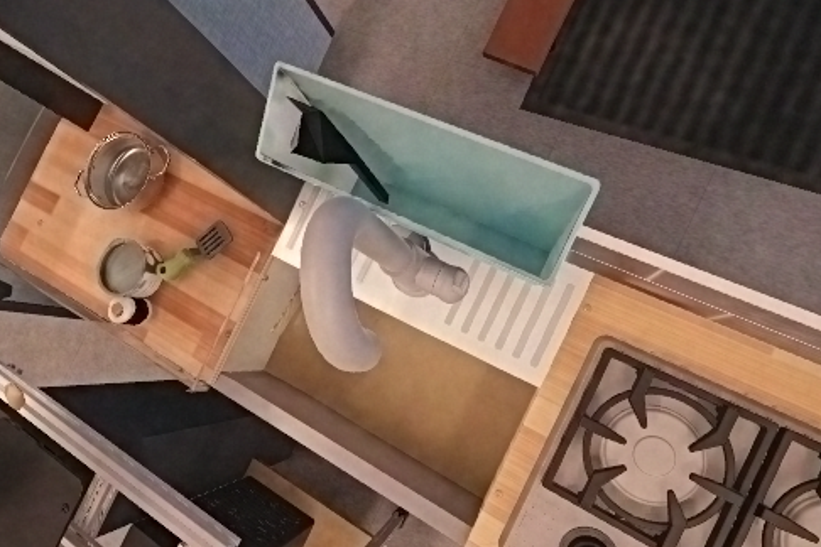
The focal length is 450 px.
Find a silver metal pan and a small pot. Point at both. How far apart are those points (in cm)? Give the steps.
Silver metal pan: at (132, 188), depth ≈ 56.6 cm
Small pot: at (129, 265), depth ≈ 51.9 cm
Offset in the image plane ≈ 10.3 cm
Depth offset = 56.6 - 51.9 = 4.7 cm
Straight-line distance = √(offset in the image plane² + depth offset²) = √(10.3² + 4.7²) = 11.3 cm
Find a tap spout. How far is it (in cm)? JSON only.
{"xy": [325, 296], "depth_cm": 22.4}
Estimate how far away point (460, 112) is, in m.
1.034
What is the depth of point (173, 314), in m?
0.526
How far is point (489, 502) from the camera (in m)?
0.412
